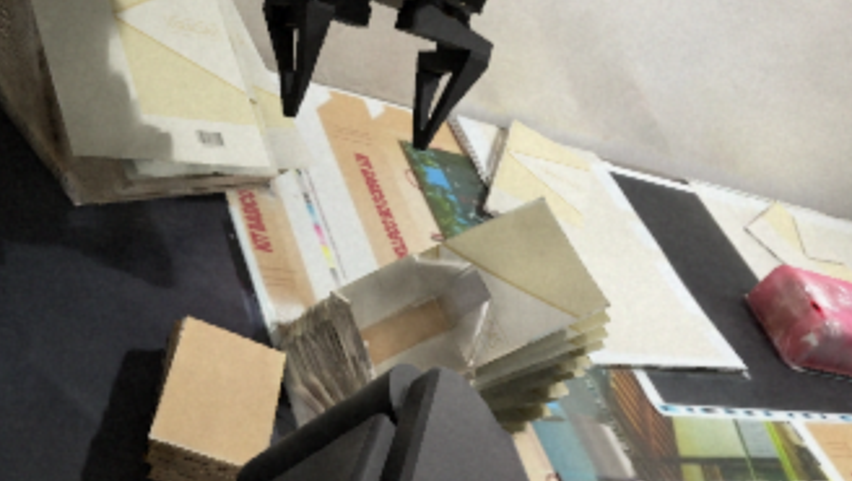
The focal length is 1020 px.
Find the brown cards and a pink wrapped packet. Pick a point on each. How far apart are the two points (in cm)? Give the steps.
Brown cards: at (219, 375), depth ≈ 64.3 cm
Pink wrapped packet: at (798, 297), depth ≈ 118.1 cm
Gap across the image ≈ 52.9 cm
Depth gap = 118.1 - 64.3 = 53.8 cm
Distance = √(gap across the image² + depth gap²) = √(52.9² + 53.8²) = 75.5 cm
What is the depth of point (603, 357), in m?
0.96
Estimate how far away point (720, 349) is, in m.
1.09
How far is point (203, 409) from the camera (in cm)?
61.6
